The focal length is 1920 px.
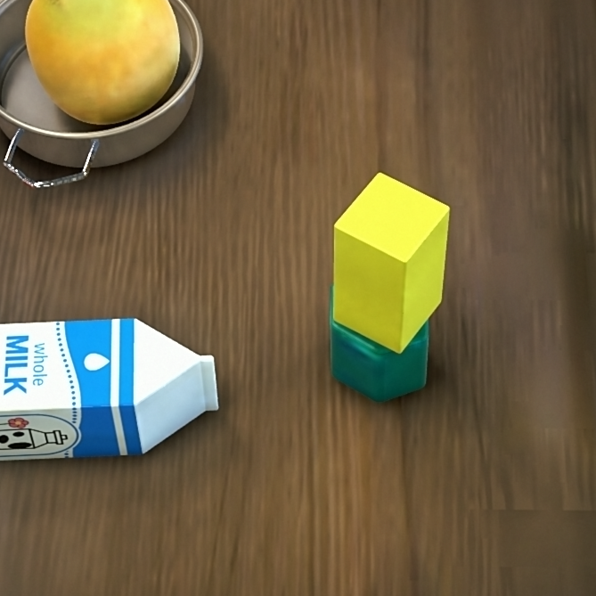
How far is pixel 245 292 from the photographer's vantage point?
0.788 m

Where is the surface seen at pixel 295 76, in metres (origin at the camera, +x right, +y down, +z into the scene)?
(-0.001, -0.099, 0.852)

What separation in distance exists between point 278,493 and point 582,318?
146 mm

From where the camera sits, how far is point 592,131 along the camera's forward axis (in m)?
0.832

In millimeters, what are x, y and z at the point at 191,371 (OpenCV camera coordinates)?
(-40, 28, 725)

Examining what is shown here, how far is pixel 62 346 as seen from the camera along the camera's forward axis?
0.728 meters

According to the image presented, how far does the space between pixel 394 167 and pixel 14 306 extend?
0.172 m

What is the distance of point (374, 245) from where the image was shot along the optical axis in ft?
2.217

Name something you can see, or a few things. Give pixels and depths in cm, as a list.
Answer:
- yellow block (407, 288): 68.9 cm
- milk carton (75, 362): 72.4 cm
- teal green block (363, 355): 73.2 cm

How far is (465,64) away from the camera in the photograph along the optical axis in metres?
0.854

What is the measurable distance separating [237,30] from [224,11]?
0.013m

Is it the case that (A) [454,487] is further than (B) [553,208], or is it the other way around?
(B) [553,208]

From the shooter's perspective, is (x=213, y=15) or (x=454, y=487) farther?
(x=213, y=15)

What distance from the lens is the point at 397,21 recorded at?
869 mm

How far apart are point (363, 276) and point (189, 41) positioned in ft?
0.636

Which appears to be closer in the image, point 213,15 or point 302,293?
point 302,293

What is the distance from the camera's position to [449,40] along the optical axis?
86.2cm

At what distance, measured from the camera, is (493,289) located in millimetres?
787
